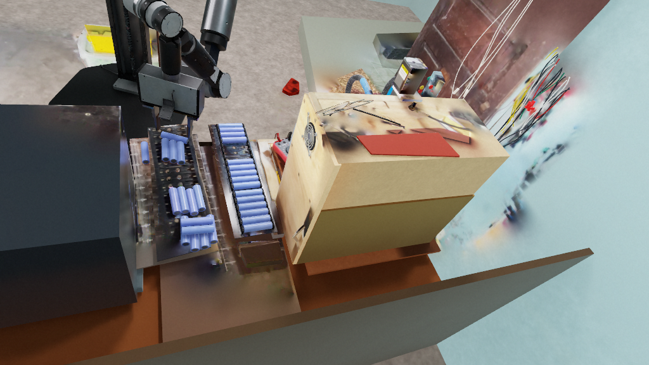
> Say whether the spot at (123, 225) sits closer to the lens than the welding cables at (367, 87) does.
Yes.
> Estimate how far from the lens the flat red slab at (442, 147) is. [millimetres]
Approx. 685 mm.
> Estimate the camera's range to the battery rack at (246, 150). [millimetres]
Approx. 998 mm.
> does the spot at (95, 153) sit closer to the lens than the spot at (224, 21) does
Yes.
